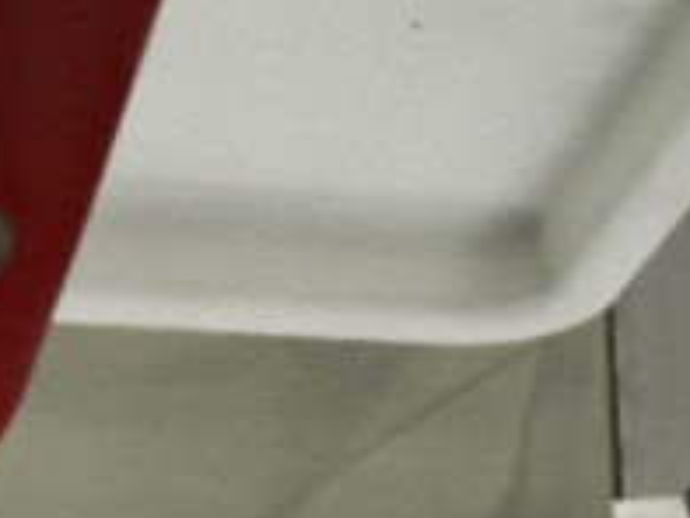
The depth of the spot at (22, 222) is 129 millimeters.
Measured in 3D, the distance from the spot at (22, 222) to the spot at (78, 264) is 361 millimeters.
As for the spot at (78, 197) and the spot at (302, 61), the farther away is the spot at (302, 61).
